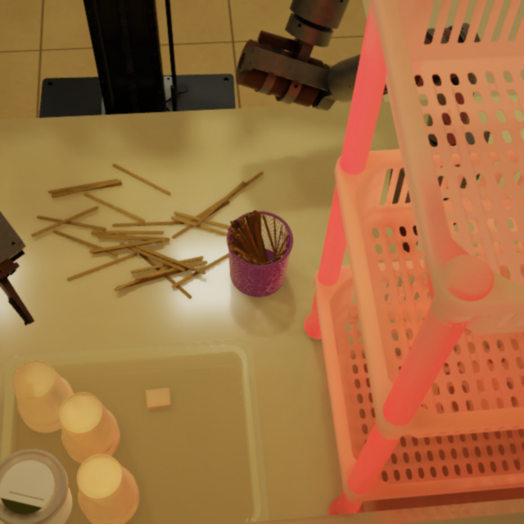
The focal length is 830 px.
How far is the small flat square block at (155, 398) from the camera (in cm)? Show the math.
Real size: about 3.1 cm
Edge pixels: (146, 399), (170, 397)
Size in the image = sqrt((170 - 146)^2 + (399 - 397)^2) = 24 px
Distance = focal length * real size / size in the image = 830 * 3.1 / 24 = 107.2 cm
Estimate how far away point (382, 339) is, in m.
0.843
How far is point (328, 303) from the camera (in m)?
1.028
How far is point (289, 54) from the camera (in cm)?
117.9
